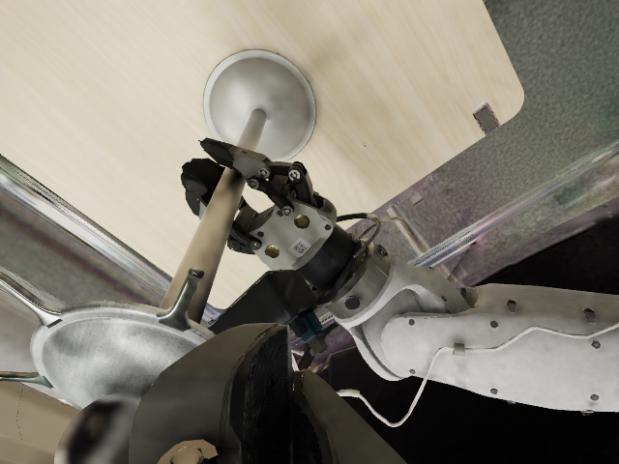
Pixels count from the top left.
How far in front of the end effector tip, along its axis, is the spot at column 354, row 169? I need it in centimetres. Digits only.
41.6

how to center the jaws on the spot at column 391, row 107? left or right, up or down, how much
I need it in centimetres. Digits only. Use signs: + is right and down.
+11.2, -12.4

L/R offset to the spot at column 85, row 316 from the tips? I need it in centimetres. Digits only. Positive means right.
-6.9

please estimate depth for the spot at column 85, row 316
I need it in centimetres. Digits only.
11.3

